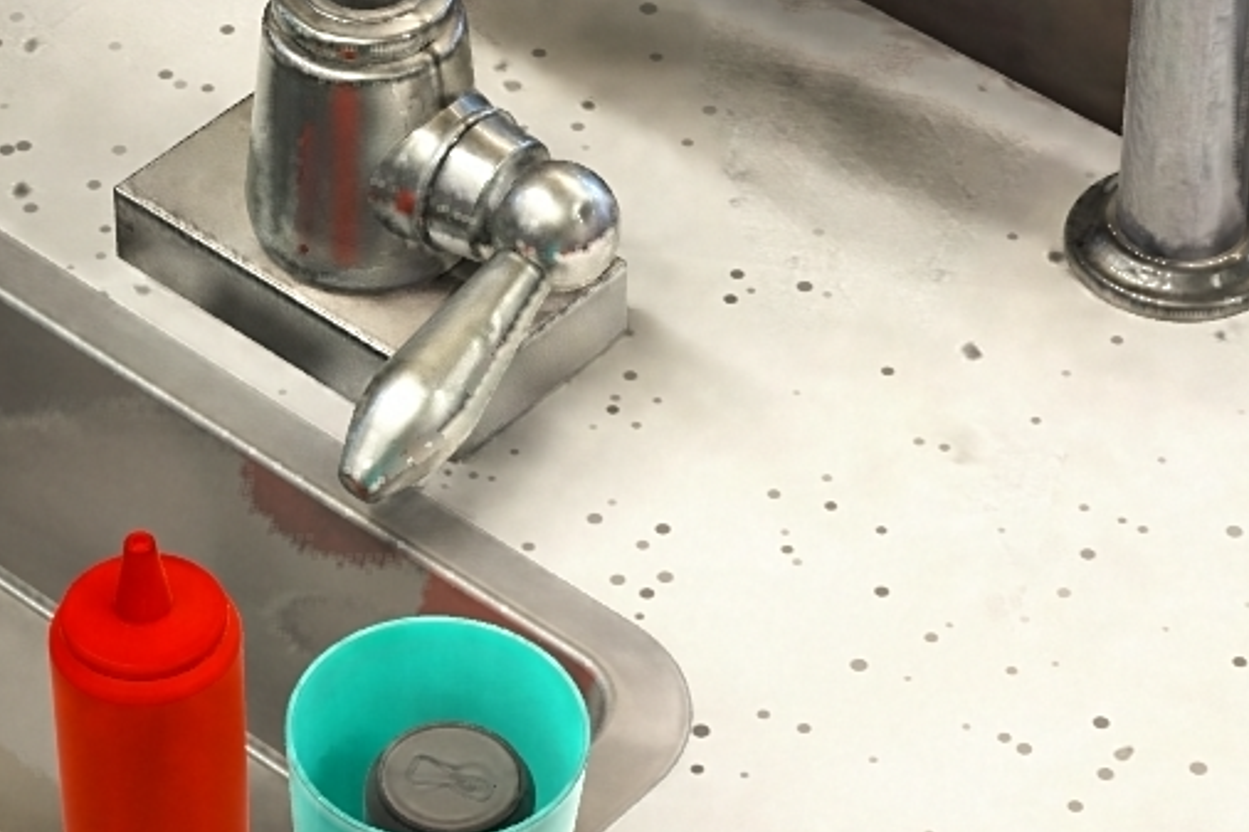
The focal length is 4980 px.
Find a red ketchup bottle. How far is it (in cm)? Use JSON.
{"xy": [159, 660], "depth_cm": 85.7}
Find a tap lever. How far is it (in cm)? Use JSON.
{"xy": [522, 230], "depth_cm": 90.6}
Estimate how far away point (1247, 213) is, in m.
0.974
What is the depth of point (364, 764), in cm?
81.6
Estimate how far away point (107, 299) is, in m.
0.963
